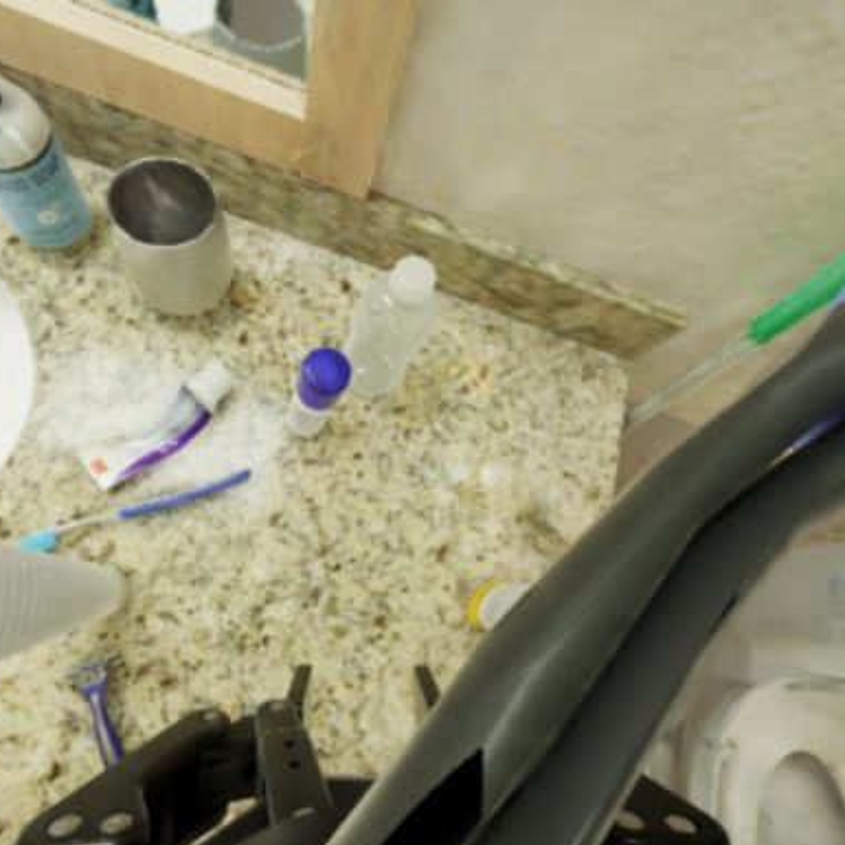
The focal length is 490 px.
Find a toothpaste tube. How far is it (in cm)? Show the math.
Location: (181, 420)
Opposite edges: (92, 474), (211, 395)
Span in the image = √((211 - 92)² + (474 - 395)²) = 143 px
Real span ≈ 11.3 cm
Distance = focal length × real span / span in the image = 490 × 11.3 / 143 = 38.7 cm
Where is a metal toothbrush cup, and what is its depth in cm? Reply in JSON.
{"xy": [163, 242], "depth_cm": 44.7}
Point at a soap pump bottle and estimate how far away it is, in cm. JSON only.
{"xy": [31, 189], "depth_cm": 37.5}
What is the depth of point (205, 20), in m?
0.334
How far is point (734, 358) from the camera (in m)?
0.401
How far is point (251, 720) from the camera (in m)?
0.149
